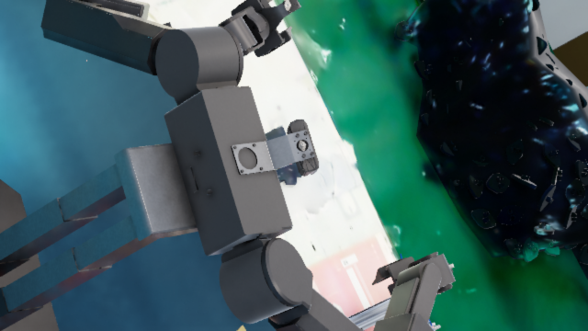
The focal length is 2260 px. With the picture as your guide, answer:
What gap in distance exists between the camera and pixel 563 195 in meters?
4.925

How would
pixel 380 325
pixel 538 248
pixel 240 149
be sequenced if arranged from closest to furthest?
pixel 240 149, pixel 380 325, pixel 538 248

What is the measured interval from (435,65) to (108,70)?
2.826 ft

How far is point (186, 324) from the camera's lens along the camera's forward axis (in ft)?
16.985

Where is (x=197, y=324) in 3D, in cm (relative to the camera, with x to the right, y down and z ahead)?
(-22.3, 36.4, 519.4)

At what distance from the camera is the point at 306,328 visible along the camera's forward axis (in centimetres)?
386.5

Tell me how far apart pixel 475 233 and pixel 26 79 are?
3.634ft

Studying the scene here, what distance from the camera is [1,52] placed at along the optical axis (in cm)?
511.9

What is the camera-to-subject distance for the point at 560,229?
490.3cm

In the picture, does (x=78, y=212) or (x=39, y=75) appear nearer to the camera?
(x=78, y=212)

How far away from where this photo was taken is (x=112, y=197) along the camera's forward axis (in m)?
3.940

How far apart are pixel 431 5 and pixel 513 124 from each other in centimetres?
31.5

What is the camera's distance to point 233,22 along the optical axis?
13.550 feet

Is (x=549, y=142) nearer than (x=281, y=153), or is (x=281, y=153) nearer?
(x=281, y=153)

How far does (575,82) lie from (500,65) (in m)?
0.324

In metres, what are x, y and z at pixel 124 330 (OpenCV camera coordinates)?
(-0.380, 0.369, 5.066)

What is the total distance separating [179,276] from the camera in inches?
205.14

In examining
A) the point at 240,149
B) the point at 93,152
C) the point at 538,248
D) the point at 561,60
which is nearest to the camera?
the point at 240,149

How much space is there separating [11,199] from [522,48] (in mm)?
1140

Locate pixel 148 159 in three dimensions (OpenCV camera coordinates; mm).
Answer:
(-248, -10, 3854)

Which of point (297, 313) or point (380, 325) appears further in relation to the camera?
point (380, 325)

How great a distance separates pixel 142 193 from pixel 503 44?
130.1 cm

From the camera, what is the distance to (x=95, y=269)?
13.180 feet
